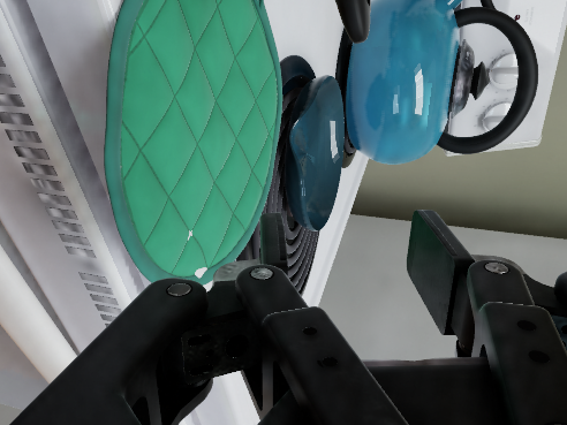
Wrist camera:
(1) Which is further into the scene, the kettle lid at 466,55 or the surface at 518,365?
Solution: The kettle lid at 466,55
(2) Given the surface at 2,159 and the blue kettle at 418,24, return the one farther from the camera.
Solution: The blue kettle at 418,24
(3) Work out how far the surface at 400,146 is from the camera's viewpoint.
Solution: 600 mm
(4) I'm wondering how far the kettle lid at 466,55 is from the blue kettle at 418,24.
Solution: 75 mm
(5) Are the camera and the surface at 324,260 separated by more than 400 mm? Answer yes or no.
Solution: Yes
